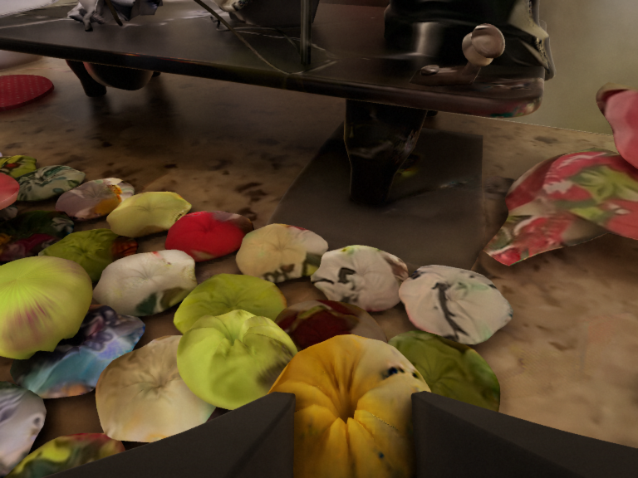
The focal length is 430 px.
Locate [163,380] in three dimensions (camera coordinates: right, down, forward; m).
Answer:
(-0.045, 0.041, 0.125)

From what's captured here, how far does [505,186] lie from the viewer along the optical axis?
22.7cm

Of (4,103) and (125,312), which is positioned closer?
(125,312)

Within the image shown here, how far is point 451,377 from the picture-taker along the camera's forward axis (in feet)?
0.407

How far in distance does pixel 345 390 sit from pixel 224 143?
0.238 meters

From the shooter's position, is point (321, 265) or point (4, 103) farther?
point (4, 103)

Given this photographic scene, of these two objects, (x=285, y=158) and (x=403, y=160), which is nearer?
(x=403, y=160)

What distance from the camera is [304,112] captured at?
320 mm

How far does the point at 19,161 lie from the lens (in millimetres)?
242

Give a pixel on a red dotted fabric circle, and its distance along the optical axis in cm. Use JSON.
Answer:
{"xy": [21, 89], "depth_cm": 36.0}

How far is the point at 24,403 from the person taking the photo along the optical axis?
118 mm

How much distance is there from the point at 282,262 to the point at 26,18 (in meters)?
0.252

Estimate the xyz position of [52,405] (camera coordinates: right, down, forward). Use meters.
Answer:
(-0.077, 0.048, 0.125)

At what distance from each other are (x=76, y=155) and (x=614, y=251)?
0.942ft

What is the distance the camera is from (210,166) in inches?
9.79

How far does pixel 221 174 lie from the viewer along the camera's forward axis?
0.240 meters

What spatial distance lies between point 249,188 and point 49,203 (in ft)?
0.325

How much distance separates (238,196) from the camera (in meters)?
0.221
